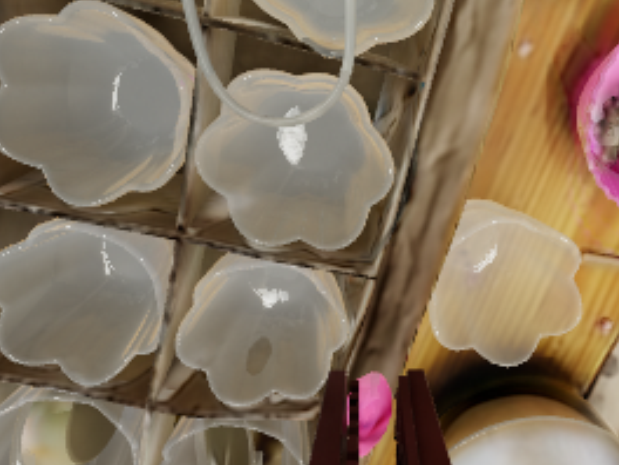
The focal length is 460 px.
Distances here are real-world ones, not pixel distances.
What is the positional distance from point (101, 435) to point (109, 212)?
0.10 metres

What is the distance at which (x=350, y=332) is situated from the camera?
15.6cm

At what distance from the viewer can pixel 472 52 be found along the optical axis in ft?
0.36

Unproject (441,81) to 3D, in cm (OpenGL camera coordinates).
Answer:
(3.6, 4.1, -11.5)

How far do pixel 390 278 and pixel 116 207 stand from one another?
0.287ft

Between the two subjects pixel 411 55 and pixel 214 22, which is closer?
pixel 214 22

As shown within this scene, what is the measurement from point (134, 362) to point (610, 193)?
180mm

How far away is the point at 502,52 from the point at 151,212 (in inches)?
4.48

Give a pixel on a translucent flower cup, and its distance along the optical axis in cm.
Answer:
(256, 339), 18.8 cm

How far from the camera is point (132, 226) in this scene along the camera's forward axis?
14.1 centimetres

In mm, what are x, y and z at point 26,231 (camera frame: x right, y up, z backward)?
(-95, 2, -172)

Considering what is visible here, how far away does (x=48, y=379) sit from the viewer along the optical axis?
0.543ft

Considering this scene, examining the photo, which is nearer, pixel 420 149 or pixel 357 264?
pixel 420 149

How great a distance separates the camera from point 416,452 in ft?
0.28

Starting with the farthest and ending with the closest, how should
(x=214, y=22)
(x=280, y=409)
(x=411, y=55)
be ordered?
1. (x=280, y=409)
2. (x=411, y=55)
3. (x=214, y=22)

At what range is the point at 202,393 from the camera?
0.556 feet

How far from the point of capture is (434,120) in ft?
0.39

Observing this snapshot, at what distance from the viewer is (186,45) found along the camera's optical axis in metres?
0.17
